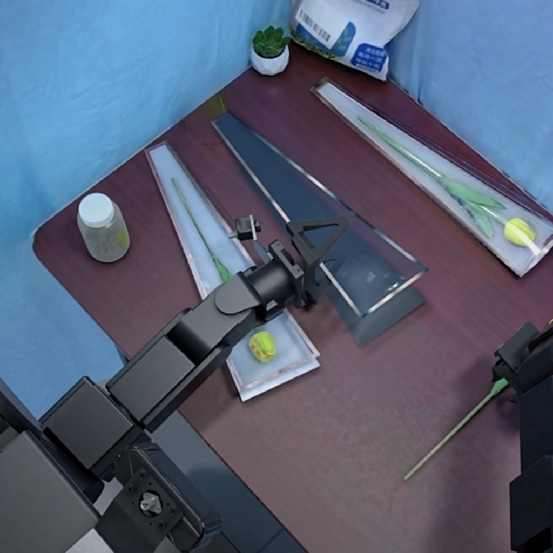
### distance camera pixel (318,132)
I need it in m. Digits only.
1.52

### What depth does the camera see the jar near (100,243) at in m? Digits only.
1.37

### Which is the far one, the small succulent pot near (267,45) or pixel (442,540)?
small succulent pot near (267,45)

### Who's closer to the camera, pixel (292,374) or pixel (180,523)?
pixel (180,523)

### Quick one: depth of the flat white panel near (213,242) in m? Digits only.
1.42

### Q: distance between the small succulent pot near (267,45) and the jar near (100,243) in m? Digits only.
0.41

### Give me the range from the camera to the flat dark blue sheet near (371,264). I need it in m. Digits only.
1.34

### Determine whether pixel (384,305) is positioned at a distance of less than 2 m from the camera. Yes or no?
Yes.

